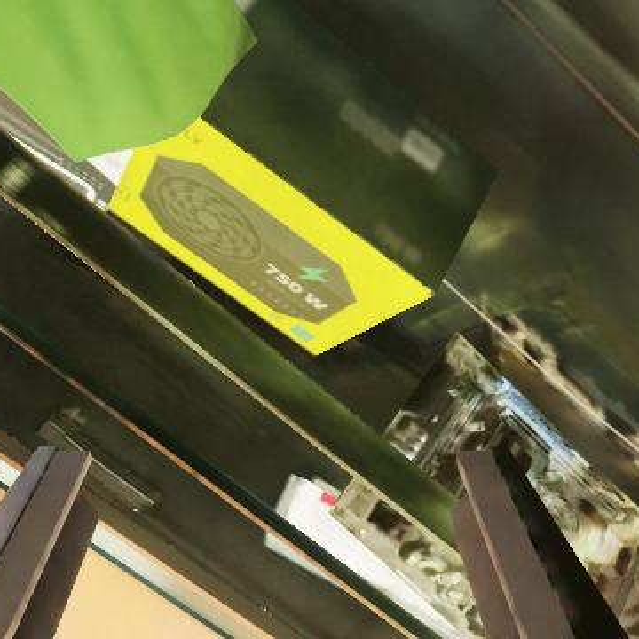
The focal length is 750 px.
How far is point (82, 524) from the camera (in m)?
0.168
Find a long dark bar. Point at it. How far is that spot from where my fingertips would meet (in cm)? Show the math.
Where the fingertips would meet: at (275, 447), depth ≈ 18.8 cm
Long dark bar: at (66, 433), depth ≈ 73.5 cm
Ahead = object depth − fingertip depth = 73.5 − 18.8 = 54.7 cm
Right of the fingertips ≈ -21.6 cm
Down from the fingertips ≈ 8.0 cm
Straight-line distance = √(ahead² + right² + down²) = √(54.7² + (-21.6)² + 8.0²) = 59.4 cm
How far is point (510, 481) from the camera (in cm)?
15.6
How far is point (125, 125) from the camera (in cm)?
28.5
